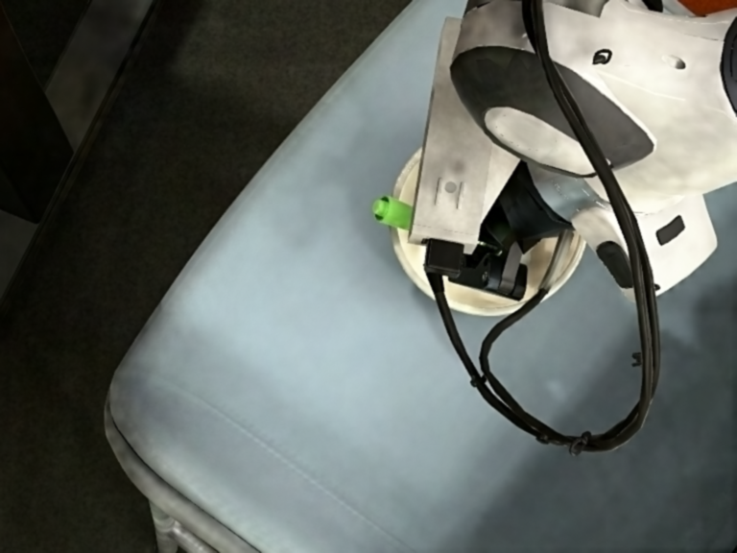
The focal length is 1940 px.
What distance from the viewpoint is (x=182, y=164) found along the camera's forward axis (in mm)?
1997

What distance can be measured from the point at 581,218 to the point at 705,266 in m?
0.26

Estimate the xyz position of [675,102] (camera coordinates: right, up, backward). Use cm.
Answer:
(15.3, 8.7, -96.6)

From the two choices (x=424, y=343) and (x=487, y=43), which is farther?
(x=424, y=343)

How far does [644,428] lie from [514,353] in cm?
10.0

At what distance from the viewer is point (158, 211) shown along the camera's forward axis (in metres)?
1.98

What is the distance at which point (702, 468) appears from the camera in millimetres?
1293

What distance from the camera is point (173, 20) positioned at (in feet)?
6.70

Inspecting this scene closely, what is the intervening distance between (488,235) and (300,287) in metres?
0.16

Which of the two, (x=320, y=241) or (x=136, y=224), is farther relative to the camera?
(x=136, y=224)

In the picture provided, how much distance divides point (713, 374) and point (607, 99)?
0.39 metres

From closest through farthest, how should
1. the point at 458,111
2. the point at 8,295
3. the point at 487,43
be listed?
the point at 487,43
the point at 458,111
the point at 8,295

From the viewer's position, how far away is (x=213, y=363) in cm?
129.9

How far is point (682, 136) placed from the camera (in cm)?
98.1

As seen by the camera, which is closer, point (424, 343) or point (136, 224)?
point (424, 343)

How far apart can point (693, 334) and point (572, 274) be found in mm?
91

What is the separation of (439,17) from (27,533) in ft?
2.54

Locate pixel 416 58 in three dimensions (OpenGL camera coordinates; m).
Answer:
(0.034, 0.154, -1.369)

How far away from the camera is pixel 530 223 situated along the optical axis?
3.770ft

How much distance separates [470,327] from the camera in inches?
51.83

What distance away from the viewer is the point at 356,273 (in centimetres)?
132.4

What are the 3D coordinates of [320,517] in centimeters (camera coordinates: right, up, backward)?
(-3.1, -15.6, -125.5)

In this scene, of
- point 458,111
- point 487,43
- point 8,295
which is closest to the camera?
point 487,43
